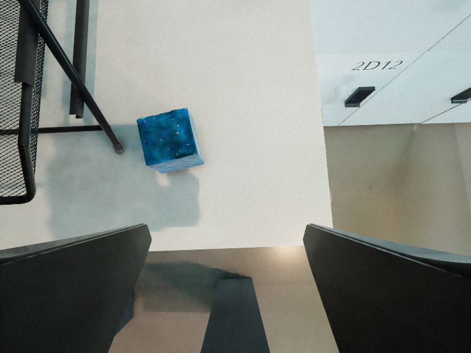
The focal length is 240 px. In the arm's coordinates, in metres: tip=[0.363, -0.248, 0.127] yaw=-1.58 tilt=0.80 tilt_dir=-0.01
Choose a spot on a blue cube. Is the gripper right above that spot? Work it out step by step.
Blue cube: at (177, 151)
Where the gripper would land: (232, 219)
Error right in the image ≈ -0.060 m
Error up in the image ≈ 0.075 m
Image right, in the arm's axes = (cos(yaw), sin(yaw)) = (cos(-1.58), sin(-1.58)) = (-0.009, -1.000)
Image up, in the arm's axes = (-sin(yaw), cos(yaw)) = (1.000, -0.009)
Move = error right × image right + error up × image up = -0.060 × (-0.009, -1.000) + 0.075 × (1.000, -0.009) = (0.076, 0.059) m
Target = tip + move = (0.363, -0.248) + (0.076, 0.059) = (0.439, -0.189) m
Length of the move = √(0.076² + 0.059²) = 0.096 m
Lined up (within 0.02 m)? 0.096 ≥ 0.02, so no
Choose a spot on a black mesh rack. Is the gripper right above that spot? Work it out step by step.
Black mesh rack: at (30, 37)
Where the gripper would land: (232, 219)
Error right in the image ≈ -0.157 m
Error up in the image ≈ 0.146 m
Image right, in the arm's axes = (cos(yaw), sin(yaw)) = (cos(-1.58), sin(-1.58)) = (-0.009, -1.000)
Image up, in the arm's axes = (-sin(yaw), cos(yaw)) = (1.000, -0.009)
Move = error right × image right + error up × image up = -0.157 × (-0.009, -1.000) + 0.146 × (1.000, -0.009) = (0.147, 0.156) m
Target = tip + move = (0.363, -0.248) + (0.147, 0.156) = (0.510, -0.092) m
Length of the move = √(0.147² + 0.156²) = 0.214 m
Lined up (within 0.02 m)? 0.214 ≥ 0.02, so no
